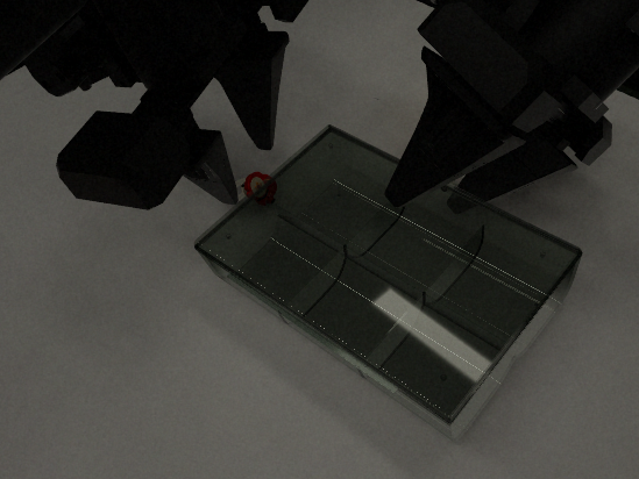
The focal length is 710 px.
How much greater is the camera distance to the clear grey compartment box at (x=445, y=272) than to the spot at (x=9, y=23)? No need to be exact.
=> 9 cm
How much greater is the camera distance to the spot at (x=567, y=130) than to the spot at (x=101, y=194)? No need to be exact.
=> 6 cm
what depth is the spot at (x=186, y=12) at
No need to be exact.
=> 35 cm
the depth at the spot at (x=490, y=92)? No need to be exact.
=> 28 cm
What is the distance between the camera and the spot at (x=255, y=174)? No need to be exact.
=> 47 cm
